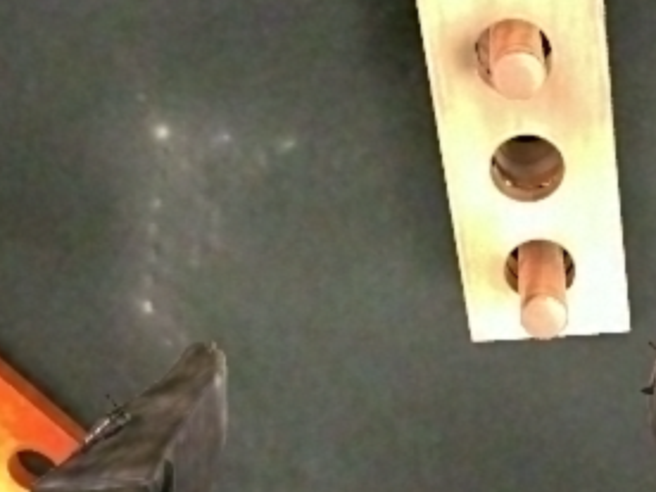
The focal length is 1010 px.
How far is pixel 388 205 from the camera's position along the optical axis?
20.4 centimetres

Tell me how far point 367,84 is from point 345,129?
10 mm

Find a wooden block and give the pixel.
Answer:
(564, 15)

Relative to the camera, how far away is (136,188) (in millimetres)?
212

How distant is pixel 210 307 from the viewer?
22.3cm

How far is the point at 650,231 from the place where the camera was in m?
0.196

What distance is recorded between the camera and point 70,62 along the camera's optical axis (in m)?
0.201

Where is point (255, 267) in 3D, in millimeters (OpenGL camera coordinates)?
(-15, -4, -216)

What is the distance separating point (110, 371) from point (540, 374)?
0.097 meters

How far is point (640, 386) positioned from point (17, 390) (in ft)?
0.454

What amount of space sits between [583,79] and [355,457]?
0.371ft

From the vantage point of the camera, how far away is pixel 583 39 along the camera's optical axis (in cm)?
15.5

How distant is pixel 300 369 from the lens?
227mm

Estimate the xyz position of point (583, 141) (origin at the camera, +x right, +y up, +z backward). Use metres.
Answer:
(0.042, 0.017, -0.164)

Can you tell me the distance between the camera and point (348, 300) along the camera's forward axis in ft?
0.709
